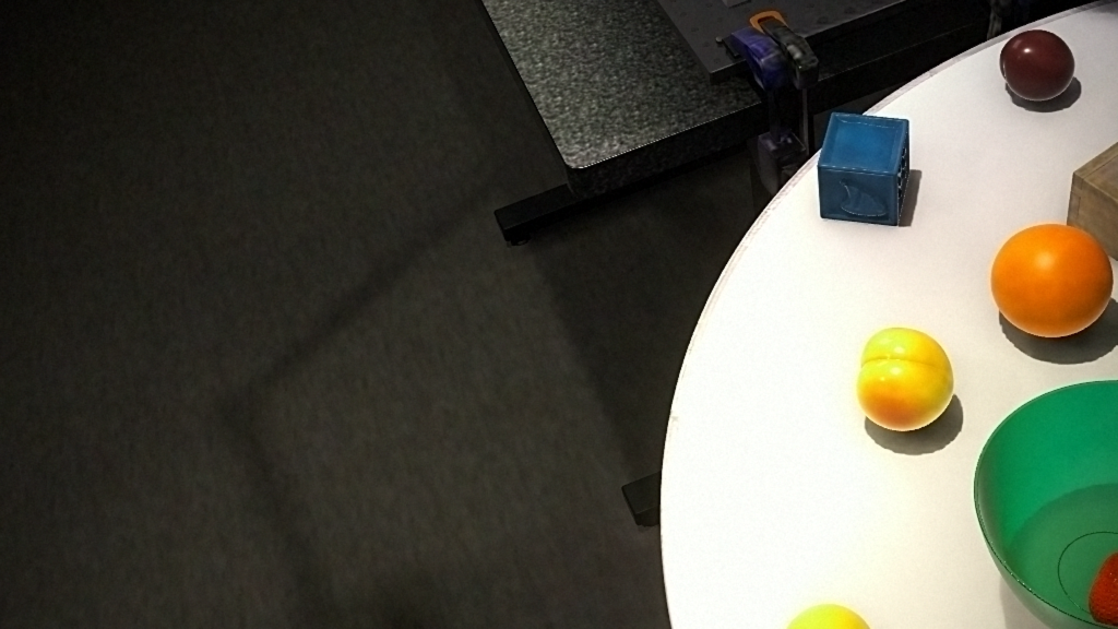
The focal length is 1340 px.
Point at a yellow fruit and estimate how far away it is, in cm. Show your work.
Location: (898, 383)
Endpoints: (896, 430), (915, 330)
Size in the image = √((915 − 896)² + (430 − 330)²) = 102 px
Physical size ≈ 6.2 cm
Depth = focal length × physical size ÷ size in the image = 1340 × 6.2 ÷ 102 = 81.5 cm
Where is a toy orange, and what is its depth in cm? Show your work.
Location: (1034, 285)
Endpoints: (1051, 224), (1051, 337)
Size in the image = 337 − 224 = 113 px
Physical size ≈ 7.0 cm
Depth = focal length × physical size ÷ size in the image = 1340 × 7.0 ÷ 113 = 83.0 cm
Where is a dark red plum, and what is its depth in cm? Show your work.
Location: (1049, 57)
Endpoints: (1011, 38), (1063, 91)
Size in the image = √((1063 − 1011)² + (91 − 38)²) = 74 px
Physical size ≈ 5.4 cm
Depth = focal length × physical size ÷ size in the image = 1340 × 5.4 ÷ 74 = 97.8 cm
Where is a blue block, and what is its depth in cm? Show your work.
Location: (854, 164)
Endpoints: (857, 221), (868, 115)
Size in the image = √((868 − 857)² + (221 − 115)²) = 107 px
Physical size ≈ 7.5 cm
Depth = focal length × physical size ÷ size in the image = 1340 × 7.5 ÷ 107 = 93.9 cm
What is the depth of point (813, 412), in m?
0.85
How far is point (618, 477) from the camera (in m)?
2.13
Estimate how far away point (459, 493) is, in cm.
216.8
